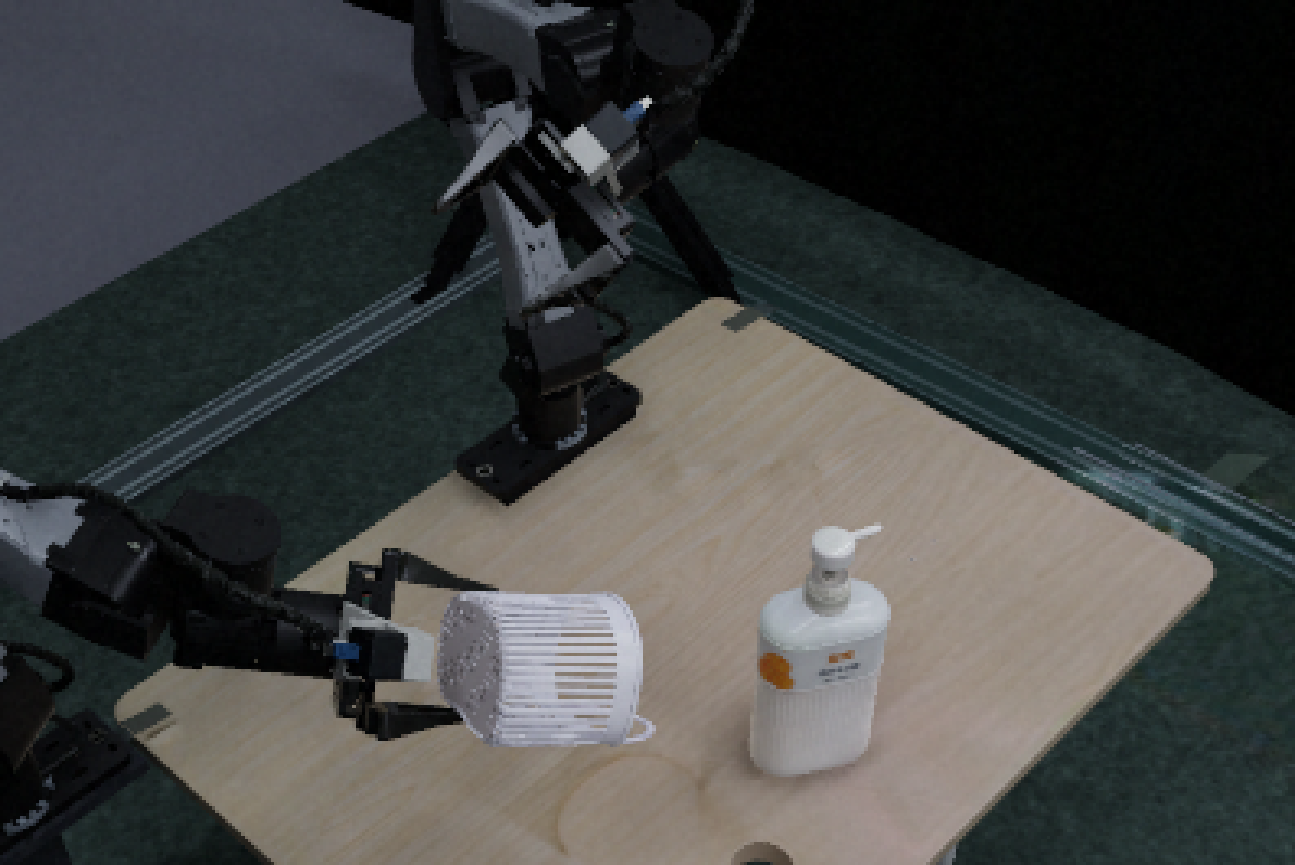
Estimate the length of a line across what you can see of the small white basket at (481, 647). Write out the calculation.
Actual size: about 10.0 cm
Edges: (546, 594), (546, 747)
Size in the image = 747 - 594 = 153 px
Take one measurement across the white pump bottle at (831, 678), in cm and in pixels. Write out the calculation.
Actual size: about 9.7 cm
Edges: (756, 672), (877, 682)
Size in the image = sqrt((877 - 756)^2 + (682 - 672)^2) = 121 px
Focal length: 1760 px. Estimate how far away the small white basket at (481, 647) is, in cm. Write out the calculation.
Distance = focal length * actual size / size in the image = 1760 * 10.0 / 153 = 115.0 cm
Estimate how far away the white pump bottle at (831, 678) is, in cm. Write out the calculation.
Distance = focal length * actual size / size in the image = 1760 * 9.7 / 121 = 141.1 cm
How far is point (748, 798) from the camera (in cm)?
142.4
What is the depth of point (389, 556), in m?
1.149
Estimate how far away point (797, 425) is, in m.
1.738
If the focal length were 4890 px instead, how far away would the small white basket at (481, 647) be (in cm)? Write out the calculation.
Distance = focal length * actual size / size in the image = 4890 * 10.0 / 153 = 319.6 cm
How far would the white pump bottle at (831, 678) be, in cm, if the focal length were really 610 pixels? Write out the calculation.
Distance = focal length * actual size / size in the image = 610 * 9.7 / 121 = 48.9 cm
